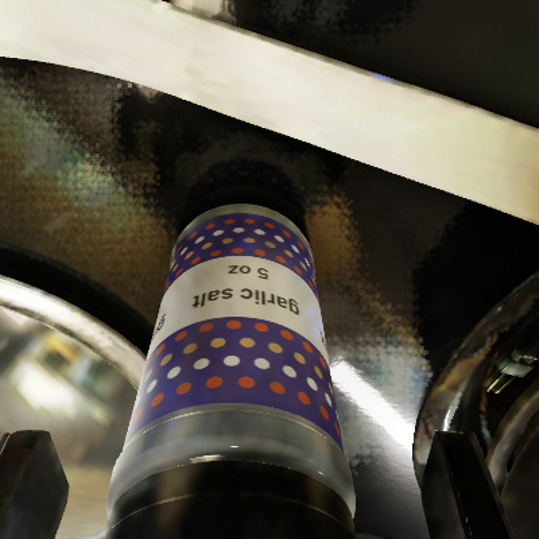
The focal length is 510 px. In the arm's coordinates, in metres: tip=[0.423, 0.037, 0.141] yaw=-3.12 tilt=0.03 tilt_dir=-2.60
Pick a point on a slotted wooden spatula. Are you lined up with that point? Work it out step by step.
Slotted wooden spatula: at (174, 47)
Going straight down, the gripper lands at: (247, 258)
Offset right in the picture ≈ -0.016 m
Offset up in the picture ≈ 0.064 m
Picture right, in the arm's axes = (cos(yaw), sin(yaw)) = (cos(-3.12), sin(-3.12)) = (-1.000, -0.022)
Picture up, in the arm's axes = (-sin(yaw), cos(yaw)) = (0.022, -1.000)
Move = offset right · picture right + offset up · picture up = -0.016 · (-1.000, -0.022) + 0.064 · (0.022, -1.000) = (0.017, -0.064) m
New position = tip + move = (0.423, 0.037) + (0.017, -0.064) = (0.440, -0.027) m
Distance to move = √(0.017² + (-0.064)²) = 0.066 m
Lined up (within 0.02 m)? 0.066 ≥ 0.02, so no
